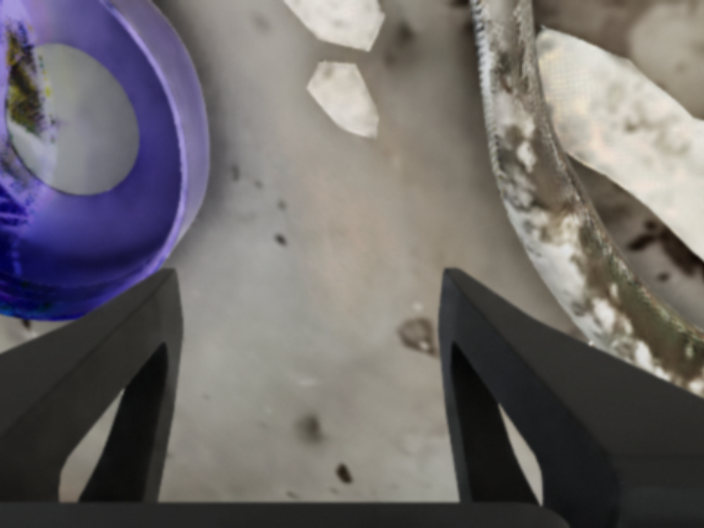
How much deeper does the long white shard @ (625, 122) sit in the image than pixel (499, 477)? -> Approximately 78mm
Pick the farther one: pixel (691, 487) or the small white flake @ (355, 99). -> The small white flake @ (355, 99)
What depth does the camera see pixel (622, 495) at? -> Approximately 67mm
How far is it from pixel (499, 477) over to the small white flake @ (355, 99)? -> Approximately 122mm
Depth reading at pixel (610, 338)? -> Approximately 195mm
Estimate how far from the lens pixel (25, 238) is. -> Approximately 248mm
